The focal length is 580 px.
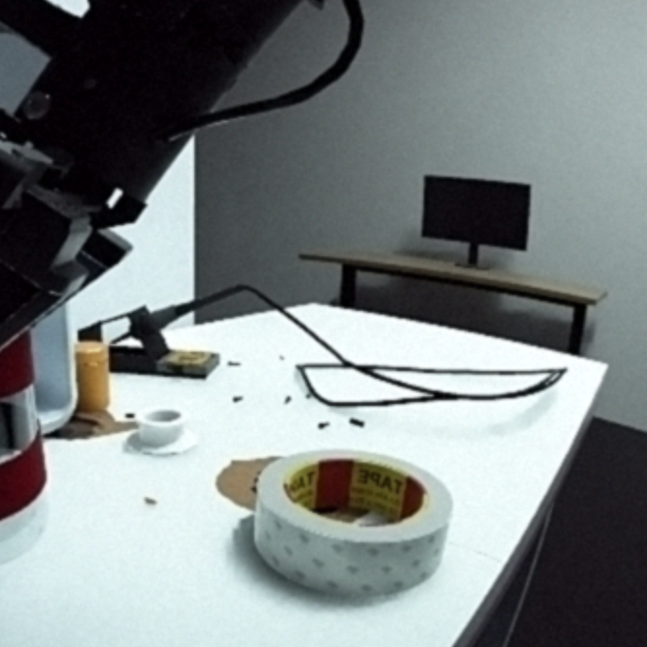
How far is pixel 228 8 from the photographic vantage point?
6.38 inches

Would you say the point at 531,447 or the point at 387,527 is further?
the point at 531,447

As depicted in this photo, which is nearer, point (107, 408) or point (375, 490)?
point (375, 490)

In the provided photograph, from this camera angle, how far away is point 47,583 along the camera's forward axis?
24.9 cm

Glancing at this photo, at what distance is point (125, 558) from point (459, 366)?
0.583 meters

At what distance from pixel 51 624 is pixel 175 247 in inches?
27.48

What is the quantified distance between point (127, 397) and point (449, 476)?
1.058ft

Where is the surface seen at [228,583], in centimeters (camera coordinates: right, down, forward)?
(-4.6, 13.3, 27.2)

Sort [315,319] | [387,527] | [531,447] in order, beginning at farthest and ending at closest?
[315,319] → [531,447] → [387,527]

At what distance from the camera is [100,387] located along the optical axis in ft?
1.635

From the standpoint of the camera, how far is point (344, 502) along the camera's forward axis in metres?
0.365

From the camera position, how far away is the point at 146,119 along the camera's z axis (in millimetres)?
165

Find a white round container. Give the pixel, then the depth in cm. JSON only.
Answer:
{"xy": [168, 428], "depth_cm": 42.3}

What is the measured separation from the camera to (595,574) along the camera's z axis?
155.8cm

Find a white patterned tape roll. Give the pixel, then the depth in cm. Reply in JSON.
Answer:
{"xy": [346, 554], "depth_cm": 26.6}

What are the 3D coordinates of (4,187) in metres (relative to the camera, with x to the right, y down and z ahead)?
(-0.063, -0.031, 0.104)

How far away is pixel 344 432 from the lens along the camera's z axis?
1.645 feet

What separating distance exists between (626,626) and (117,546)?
156.2cm

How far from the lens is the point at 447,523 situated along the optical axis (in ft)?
0.965
